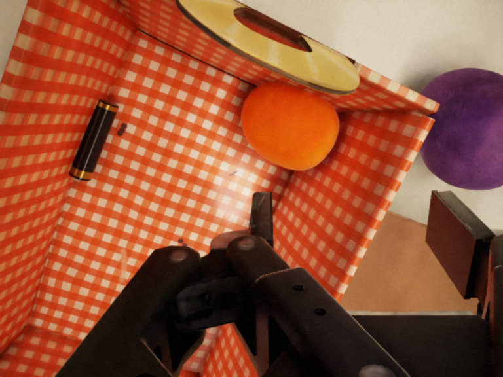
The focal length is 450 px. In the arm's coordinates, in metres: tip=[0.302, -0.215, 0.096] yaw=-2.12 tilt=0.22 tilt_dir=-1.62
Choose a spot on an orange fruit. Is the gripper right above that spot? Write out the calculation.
Orange fruit: at (306, 123)
Where the gripper would land: (292, 161)
Offset right in the image: about 0.005 m
Offset up in the image: about 0.022 m
Image right, in the arm's axes = (cos(yaw), sin(yaw)) = (cos(-2.12), sin(-2.12)) = (-0.522, -0.853)
Image up, in the arm's axes = (-sin(yaw), cos(yaw)) = (0.853, -0.522)
Move = offset right * image right + offset up * image up = 0.005 * (-0.522, -0.853) + 0.022 * (0.853, -0.522) = (0.016, -0.016) m
New position = tip + move = (0.302, -0.215) + (0.016, -0.016) = (0.318, -0.231) m
Length of the move = sqrt(0.016^2 + (-0.016)^2) = 0.023 m
Lined up (within 0.02 m)? 0.023 >= 0.02, so no
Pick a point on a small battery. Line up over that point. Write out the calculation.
Small battery: at (101, 117)
Where the gripper would land: (292, 161)
Offset right in the image: about -0.106 m
Offset up in the image: about 0.024 m
Image right, in the arm's axes = (cos(yaw), sin(yaw)) = (cos(-2.12), sin(-2.12)) = (-0.522, -0.853)
Image up, in the arm's axes = (-sin(yaw), cos(yaw)) = (0.853, -0.522)
Move = offset right * image right + offset up * image up = -0.106 * (-0.522, -0.853) + 0.024 * (0.853, -0.522) = (0.076, 0.078) m
New position = tip + move = (0.302, -0.215) + (0.076, 0.078) = (0.378, -0.137) m
Length of the move = sqrt(0.076^2 + 0.078^2) = 0.109 m
Lined up before moving (within 0.02 m)? 0.109 >= 0.02, so no
